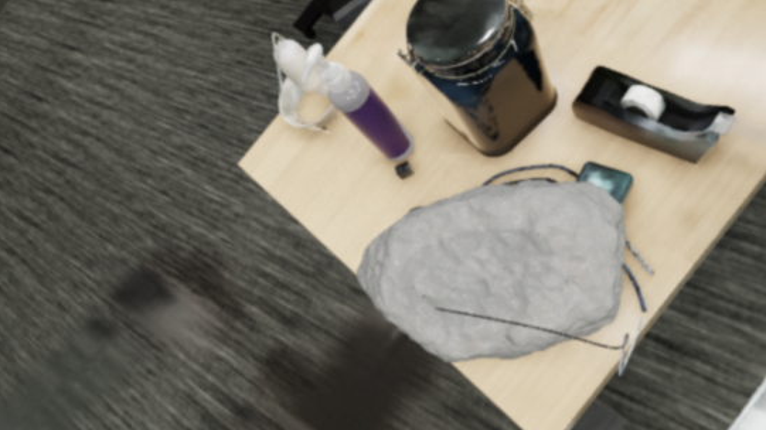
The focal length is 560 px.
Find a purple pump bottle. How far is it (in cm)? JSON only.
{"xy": [350, 103], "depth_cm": 61.5}
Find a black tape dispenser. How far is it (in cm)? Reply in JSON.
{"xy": [639, 105], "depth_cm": 58.0}
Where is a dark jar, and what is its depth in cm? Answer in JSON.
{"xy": [450, 45], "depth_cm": 54.6}
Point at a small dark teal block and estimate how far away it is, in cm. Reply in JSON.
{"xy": [599, 176], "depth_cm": 59.8}
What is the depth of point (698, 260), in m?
0.56
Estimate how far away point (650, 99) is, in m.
0.57
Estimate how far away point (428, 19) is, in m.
0.57
